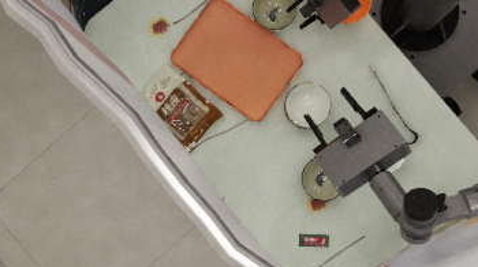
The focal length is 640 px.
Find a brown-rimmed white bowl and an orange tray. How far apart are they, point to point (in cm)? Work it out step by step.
Brown-rimmed white bowl: pixel (297, 105), depth: about 166.2 cm
Orange tray: pixel (249, 82), depth: about 170.0 cm
Gap across the image: about 13.8 cm
Depth gap = 170.0 - 166.2 = 3.8 cm
Straight-line distance = sqrt(gap across the image^2 + depth gap^2) = sqrt(13.8^2 + 3.8^2) = 14.3 cm
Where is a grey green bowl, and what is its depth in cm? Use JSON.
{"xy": [268, 2], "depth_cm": 168.7}
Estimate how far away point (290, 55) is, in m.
1.694
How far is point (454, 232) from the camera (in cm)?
127.7
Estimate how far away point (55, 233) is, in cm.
248.3
